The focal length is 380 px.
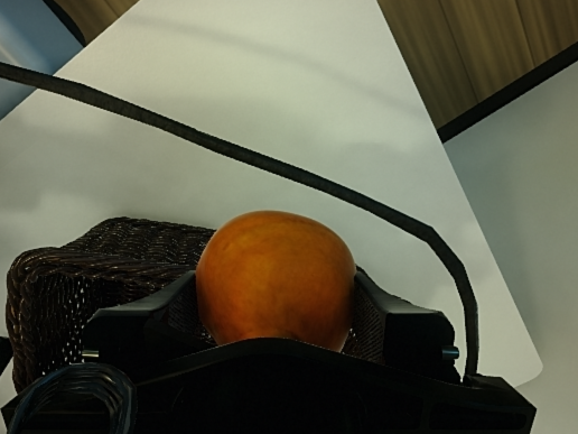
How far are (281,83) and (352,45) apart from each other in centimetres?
5.9

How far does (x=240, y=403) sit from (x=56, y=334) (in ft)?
0.911

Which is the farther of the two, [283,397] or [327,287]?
[327,287]

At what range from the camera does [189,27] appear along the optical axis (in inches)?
10.69

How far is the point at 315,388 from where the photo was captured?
100 mm

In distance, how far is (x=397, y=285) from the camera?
1.315 ft

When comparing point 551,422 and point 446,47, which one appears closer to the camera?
point 551,422

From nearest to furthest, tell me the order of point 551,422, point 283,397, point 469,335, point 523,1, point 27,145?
point 283,397 < point 469,335 < point 27,145 < point 551,422 < point 523,1

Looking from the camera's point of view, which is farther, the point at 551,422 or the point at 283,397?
the point at 551,422

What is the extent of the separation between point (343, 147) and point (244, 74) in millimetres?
99

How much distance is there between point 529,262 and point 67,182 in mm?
680

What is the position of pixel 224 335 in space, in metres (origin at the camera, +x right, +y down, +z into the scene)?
(-0.028, 0.051, 0.161)

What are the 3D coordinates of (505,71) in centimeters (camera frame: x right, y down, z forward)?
(58.7, -39.3, 106.1)

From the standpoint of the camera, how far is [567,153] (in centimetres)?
78.2

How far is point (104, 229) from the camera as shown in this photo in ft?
0.981

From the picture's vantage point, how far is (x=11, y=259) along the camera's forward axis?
0.342m

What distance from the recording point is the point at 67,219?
1.080 feet

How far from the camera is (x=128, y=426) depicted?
0.087 metres

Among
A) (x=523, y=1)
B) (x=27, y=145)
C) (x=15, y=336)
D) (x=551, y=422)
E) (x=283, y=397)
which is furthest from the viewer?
(x=523, y=1)

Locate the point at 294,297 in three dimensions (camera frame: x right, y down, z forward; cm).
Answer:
(0.2, 3.4, 16.0)

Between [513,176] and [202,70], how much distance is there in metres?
0.757

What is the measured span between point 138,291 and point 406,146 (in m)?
0.272

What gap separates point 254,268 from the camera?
158 millimetres
